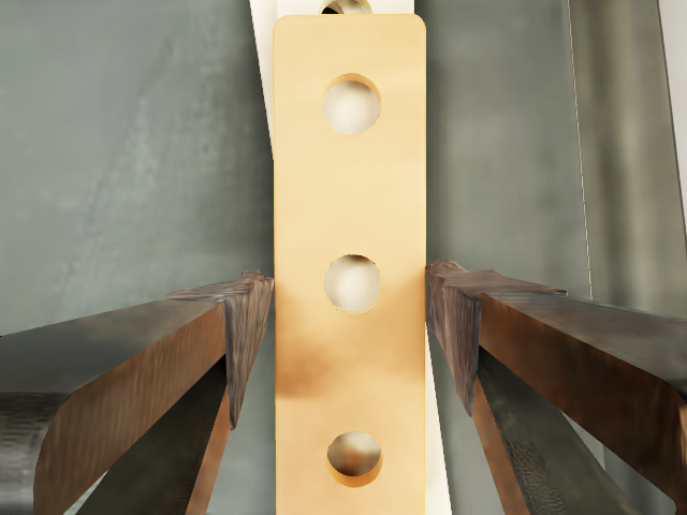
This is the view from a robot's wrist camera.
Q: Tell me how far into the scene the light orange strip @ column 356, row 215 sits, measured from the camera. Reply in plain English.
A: It's 11.8 centimetres away.
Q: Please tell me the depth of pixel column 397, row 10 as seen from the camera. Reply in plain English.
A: Roughly 12.3 centimetres.
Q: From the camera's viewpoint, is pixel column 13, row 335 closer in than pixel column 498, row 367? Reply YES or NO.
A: YES.
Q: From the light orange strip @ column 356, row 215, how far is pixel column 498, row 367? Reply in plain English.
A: Somewhere around 4.1 centimetres.
